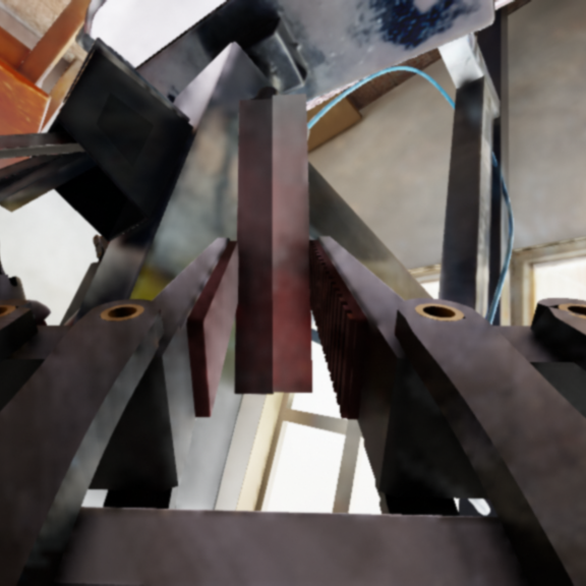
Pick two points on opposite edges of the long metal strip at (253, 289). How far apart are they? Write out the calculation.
True size ≈ 11.3 cm
Edge pixels: (253, 99), (253, 394)
Size in the image = 394 − 99 = 295 px
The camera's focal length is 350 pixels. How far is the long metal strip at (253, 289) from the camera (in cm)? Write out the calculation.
Depth = focal length × true size ÷ size in the image = 350 × 11.3 ÷ 295 = 13.4 cm
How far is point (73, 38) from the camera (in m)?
1.20
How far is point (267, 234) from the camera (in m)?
0.13
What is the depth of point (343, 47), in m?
0.29
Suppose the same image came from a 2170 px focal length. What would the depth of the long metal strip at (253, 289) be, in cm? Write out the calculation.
Depth = focal length × true size ÷ size in the image = 2170 × 11.3 ÷ 295 = 83.1 cm
